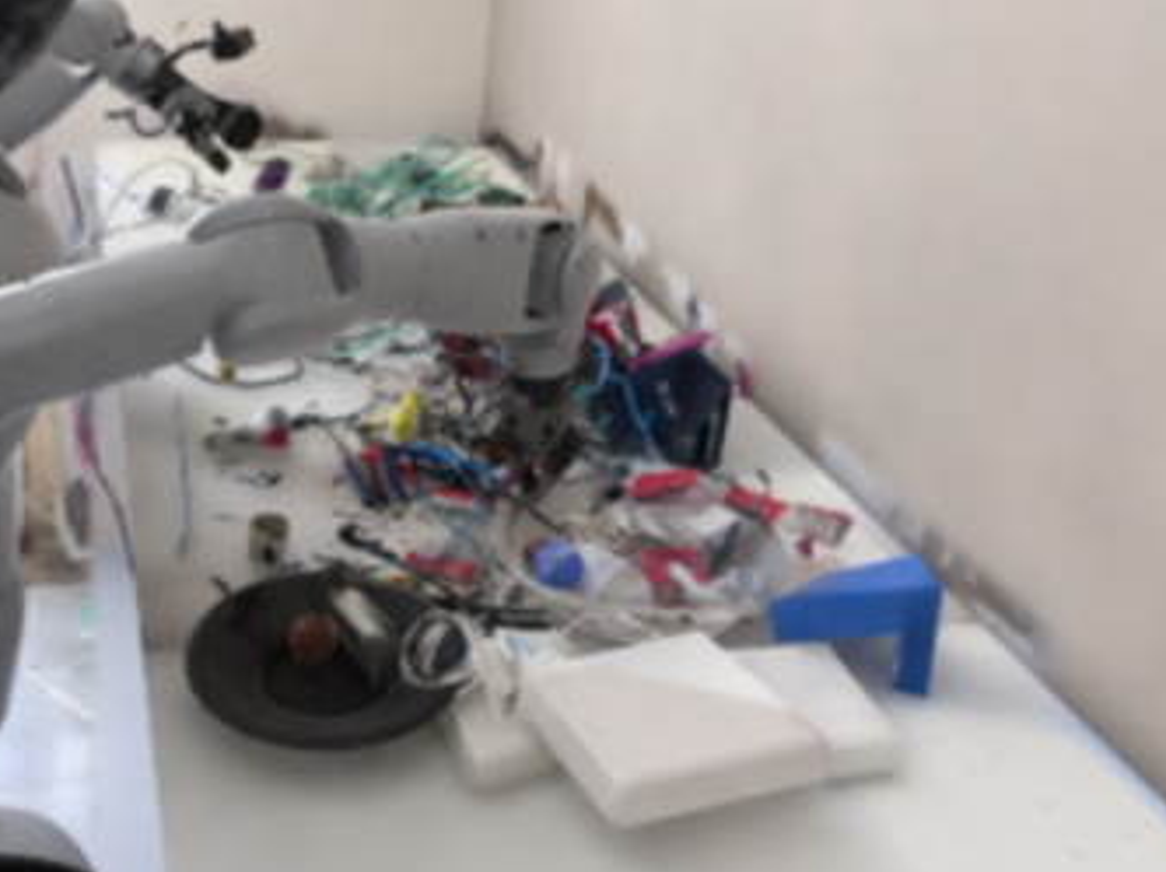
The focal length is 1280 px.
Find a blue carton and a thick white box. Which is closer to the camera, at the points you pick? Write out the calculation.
Blue carton: pixel (887, 590), depth: about 112.9 cm
Thick white box: pixel (646, 747), depth: about 96.4 cm
Depths: 96.4 < 112.9
Answer: thick white box
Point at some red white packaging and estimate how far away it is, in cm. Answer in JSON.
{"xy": [688, 565], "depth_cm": 123.7}
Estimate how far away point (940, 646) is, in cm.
123.0
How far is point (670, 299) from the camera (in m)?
1.898
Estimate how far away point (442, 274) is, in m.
1.019
